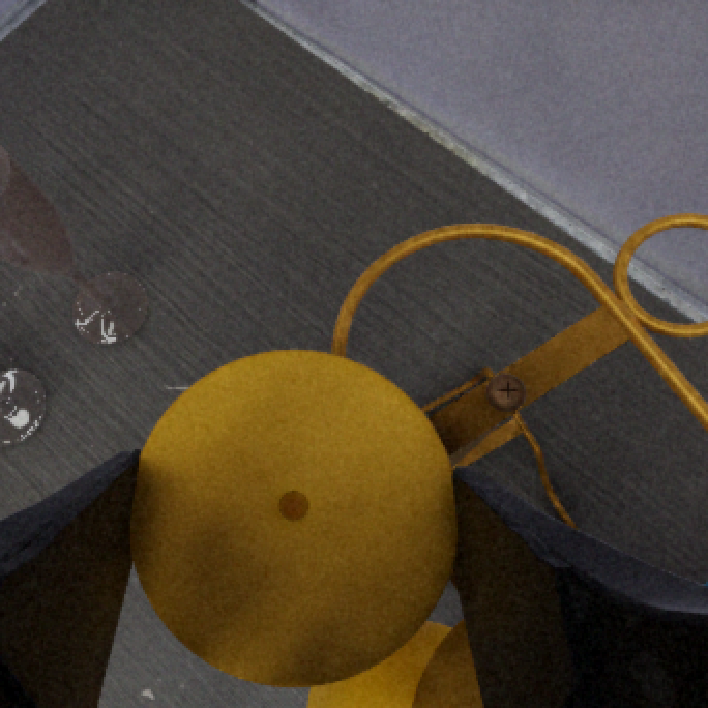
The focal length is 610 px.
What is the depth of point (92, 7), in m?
0.655
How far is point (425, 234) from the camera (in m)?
0.180
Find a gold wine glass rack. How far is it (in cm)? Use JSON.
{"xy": [510, 394], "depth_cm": 16.5}
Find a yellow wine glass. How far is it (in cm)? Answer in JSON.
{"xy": [268, 564], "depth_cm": 13.8}
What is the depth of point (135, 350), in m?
0.544
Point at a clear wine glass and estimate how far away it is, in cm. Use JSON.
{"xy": [15, 220], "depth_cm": 36.8}
